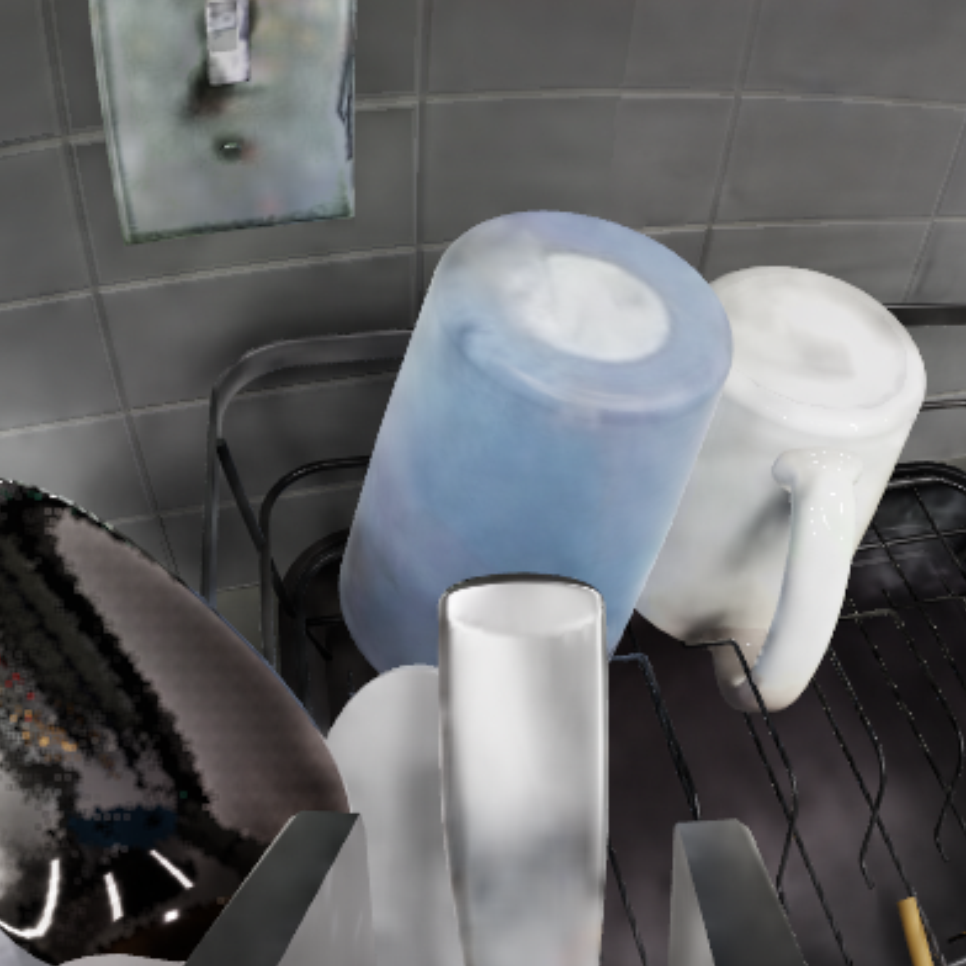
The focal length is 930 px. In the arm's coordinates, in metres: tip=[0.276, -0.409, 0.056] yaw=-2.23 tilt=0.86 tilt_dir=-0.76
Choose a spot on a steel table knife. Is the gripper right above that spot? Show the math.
Steel table knife: at (521, 765)
Spot straight below the gripper: (516, 924)
Offset right in the image ~ -0.001 m
Offset up in the image ~ 0.014 m
Image right, in the arm's axes = (cos(yaw), sin(yaw)) = (cos(-2.23), sin(-2.23)) = (-0.612, -0.790)
Image up, in the arm's axes = (-sin(yaw), cos(yaw)) = (0.790, -0.612)
Move = offset right * image right + offset up * image up = -0.001 * (-0.612, -0.790) + 0.014 * (0.790, -0.612) = (0.012, -0.008) m
Target = tip + move = (0.276, -0.409) + (0.012, -0.008) = (0.288, -0.417) m
Length of the move = sqrt(0.012**2 + (-0.008)**2) = 0.014 m
Lined up (within 0.02 m)? 0.014 < 0.02, so yes
